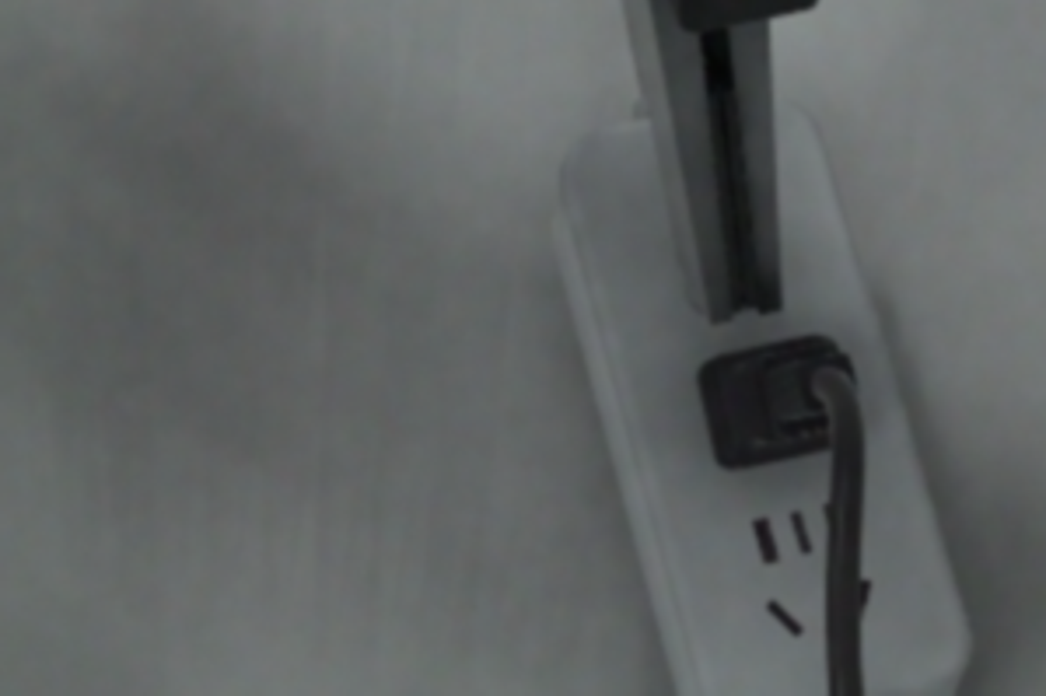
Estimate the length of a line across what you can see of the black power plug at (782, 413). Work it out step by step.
Physical size ≈ 2.0 cm
Opposite edges: (768, 343), (792, 457)
Apparent size = sqrt((792 - 768)^2 + (457 - 343)^2) = 116 px
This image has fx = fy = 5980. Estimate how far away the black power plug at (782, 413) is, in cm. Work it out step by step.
Distance from the camera = focal length * physical size / apparent size = 5980 * 2.0 / 116 = 103.1 cm
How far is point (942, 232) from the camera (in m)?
1.108
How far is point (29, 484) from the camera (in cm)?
106.8
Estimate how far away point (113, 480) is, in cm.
107.0
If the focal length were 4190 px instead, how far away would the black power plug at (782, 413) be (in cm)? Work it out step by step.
Distance from the camera = focal length * physical size / apparent size = 4190 * 2.0 / 116 = 72.2 cm
